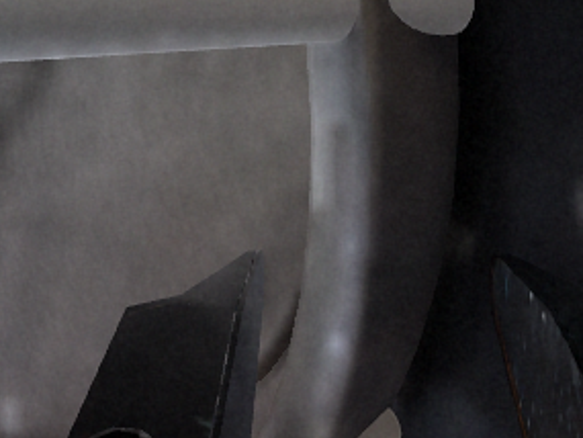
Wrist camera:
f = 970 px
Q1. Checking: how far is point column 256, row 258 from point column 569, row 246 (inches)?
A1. 2.2 inches

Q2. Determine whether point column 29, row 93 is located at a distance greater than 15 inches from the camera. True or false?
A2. false

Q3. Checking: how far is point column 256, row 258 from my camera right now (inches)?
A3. 4.9 inches

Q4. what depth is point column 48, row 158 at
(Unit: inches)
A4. 11.2 inches

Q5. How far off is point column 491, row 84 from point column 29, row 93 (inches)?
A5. 6.7 inches

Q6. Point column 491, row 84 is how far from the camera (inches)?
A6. 6.2 inches

